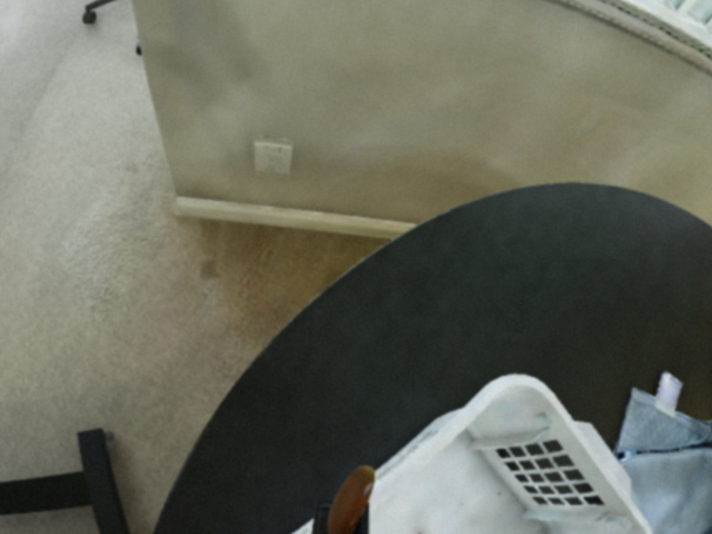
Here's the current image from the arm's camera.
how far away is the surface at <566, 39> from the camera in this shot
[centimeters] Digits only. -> 59.6
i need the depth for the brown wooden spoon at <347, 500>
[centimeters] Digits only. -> 11.8
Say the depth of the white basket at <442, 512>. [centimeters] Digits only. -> 31.5
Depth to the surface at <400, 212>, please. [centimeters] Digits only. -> 115.3
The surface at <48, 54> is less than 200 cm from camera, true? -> yes
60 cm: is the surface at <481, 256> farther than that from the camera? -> no
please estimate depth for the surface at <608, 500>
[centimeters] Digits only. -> 24.0
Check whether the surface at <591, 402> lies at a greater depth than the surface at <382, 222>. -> no
